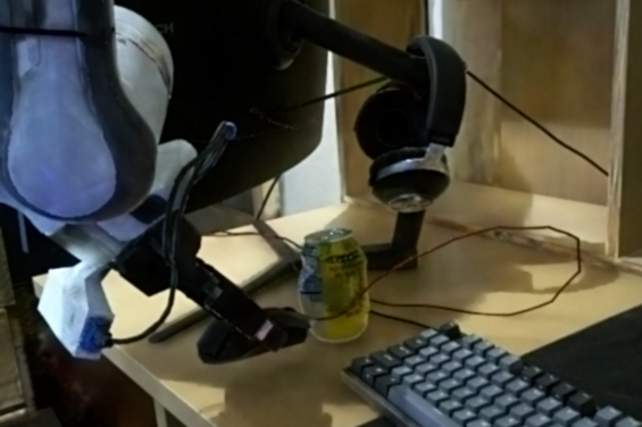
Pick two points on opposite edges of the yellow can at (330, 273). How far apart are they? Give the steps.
True size ≈ 6.9 cm
Edges: (301, 273), (365, 273)
Size in pixels = 365 - 301 = 64 px
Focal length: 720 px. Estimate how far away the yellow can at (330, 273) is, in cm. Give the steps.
Depth = focal length × true size / size in pixels = 720 × 6.9 / 64 = 77.6 cm
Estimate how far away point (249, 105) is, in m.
0.925
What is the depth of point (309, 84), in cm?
108.4
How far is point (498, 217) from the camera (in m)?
1.194
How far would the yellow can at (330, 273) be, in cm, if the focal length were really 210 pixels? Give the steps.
Depth = focal length × true size / size in pixels = 210 × 6.9 / 64 = 22.6 cm
